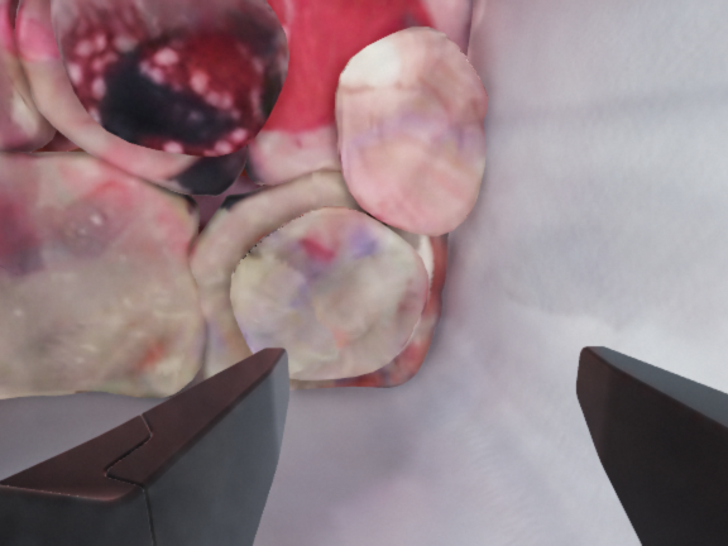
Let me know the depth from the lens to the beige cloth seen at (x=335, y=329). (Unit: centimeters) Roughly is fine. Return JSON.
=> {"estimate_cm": 34}
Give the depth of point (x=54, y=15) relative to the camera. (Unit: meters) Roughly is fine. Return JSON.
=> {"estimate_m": 0.27}
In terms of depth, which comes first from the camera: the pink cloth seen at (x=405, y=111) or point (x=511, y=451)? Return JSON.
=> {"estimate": "point (x=511, y=451)"}
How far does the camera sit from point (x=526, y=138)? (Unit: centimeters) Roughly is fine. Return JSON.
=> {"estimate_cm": 29}
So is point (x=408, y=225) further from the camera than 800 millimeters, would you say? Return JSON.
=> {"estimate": false}
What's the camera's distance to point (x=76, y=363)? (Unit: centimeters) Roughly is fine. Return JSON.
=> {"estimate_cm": 34}
